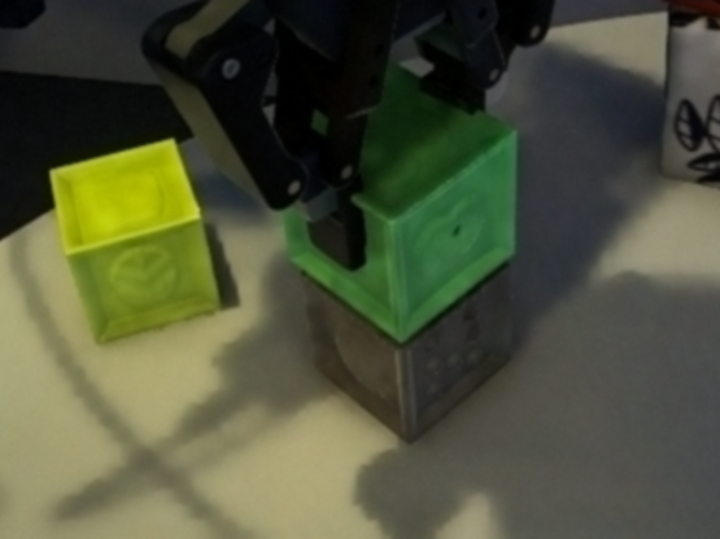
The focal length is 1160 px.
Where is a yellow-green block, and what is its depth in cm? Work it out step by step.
Pixel: (102, 213)
Endpoints: (112, 153), (156, 327)
Apparent size = √((156 - 112)² + (327 - 153)²) = 179 px
Physical size ≈ 7.5 cm
Depth = focal length × physical size / apparent size = 1160 × 7.5 / 179 = 48.6 cm
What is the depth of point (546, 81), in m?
0.575
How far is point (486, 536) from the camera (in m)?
0.392
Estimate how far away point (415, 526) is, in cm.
39.8
